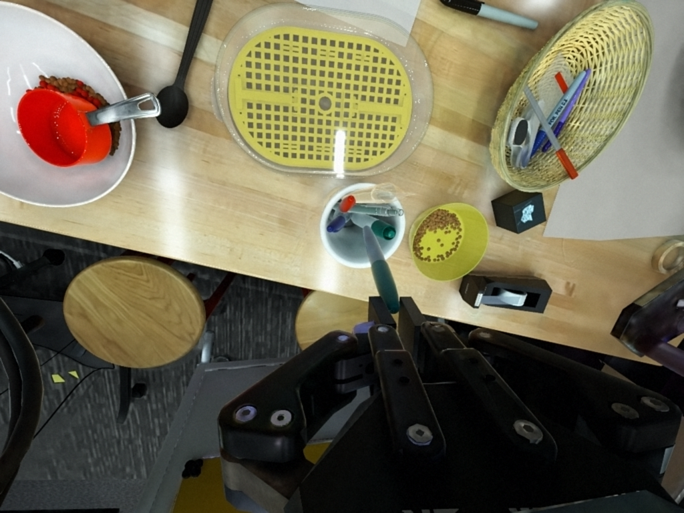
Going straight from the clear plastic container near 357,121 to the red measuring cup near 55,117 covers 33.4 cm.
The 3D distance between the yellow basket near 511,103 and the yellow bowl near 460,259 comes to 22.3 cm.
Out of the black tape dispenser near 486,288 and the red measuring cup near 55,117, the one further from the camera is the black tape dispenser.
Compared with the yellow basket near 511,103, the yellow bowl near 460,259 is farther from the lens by 11.6 cm.
